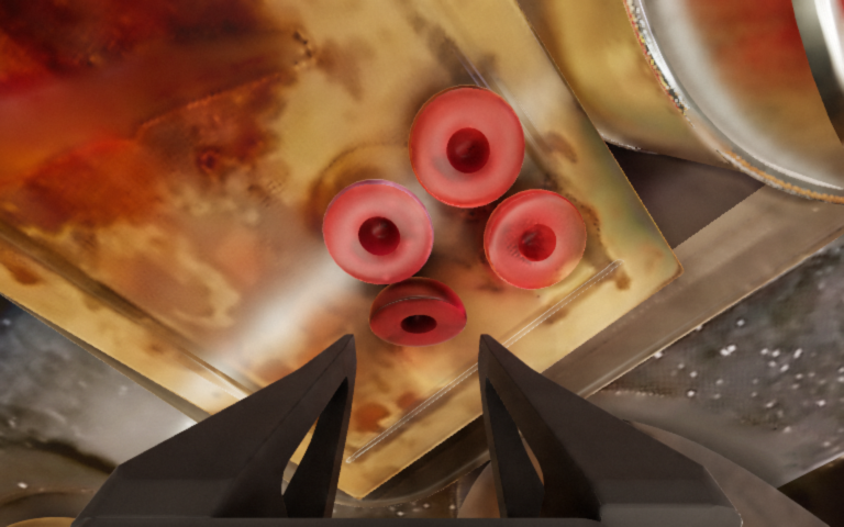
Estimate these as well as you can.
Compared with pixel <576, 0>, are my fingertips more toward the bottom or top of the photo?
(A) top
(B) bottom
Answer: (B) bottom
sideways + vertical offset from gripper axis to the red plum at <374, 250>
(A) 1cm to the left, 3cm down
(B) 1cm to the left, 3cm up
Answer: (B) 1cm to the left, 3cm up
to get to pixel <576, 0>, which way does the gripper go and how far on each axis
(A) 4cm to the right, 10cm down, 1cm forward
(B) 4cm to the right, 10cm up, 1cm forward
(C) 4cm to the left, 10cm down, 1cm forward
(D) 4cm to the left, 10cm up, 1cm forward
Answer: (B) 4cm to the right, 10cm up, 1cm forward
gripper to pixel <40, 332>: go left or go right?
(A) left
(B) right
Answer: (A) left
